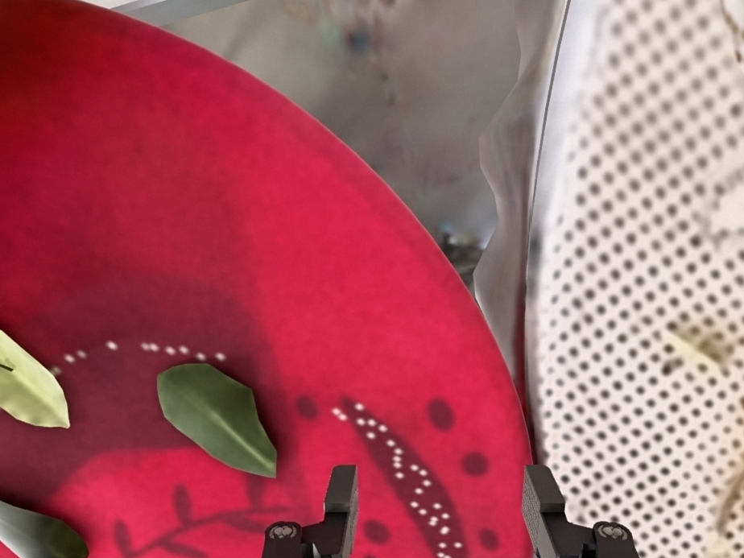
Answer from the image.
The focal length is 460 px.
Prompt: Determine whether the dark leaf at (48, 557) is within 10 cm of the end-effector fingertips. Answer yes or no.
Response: no

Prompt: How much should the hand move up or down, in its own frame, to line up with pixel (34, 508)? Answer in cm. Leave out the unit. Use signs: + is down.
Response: 5.7

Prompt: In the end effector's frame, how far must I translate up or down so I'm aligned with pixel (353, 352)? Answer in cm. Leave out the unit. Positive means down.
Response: -2.5

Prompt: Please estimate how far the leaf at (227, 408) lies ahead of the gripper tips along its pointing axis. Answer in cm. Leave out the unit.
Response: 5.6

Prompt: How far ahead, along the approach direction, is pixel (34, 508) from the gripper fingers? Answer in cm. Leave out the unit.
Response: 6.2

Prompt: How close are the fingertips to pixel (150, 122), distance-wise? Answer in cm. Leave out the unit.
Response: 17.4

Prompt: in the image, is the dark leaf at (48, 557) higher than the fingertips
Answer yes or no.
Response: no

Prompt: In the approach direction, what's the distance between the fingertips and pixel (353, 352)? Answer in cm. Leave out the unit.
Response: 6.1

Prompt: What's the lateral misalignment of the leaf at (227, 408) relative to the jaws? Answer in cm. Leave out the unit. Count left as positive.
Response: 9.1

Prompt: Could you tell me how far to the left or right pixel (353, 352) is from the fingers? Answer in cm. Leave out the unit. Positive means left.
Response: 3.5

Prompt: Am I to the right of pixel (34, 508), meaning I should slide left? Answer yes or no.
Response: yes

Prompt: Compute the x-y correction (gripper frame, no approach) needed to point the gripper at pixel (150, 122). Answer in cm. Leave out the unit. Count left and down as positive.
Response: [11.1, -12.0]

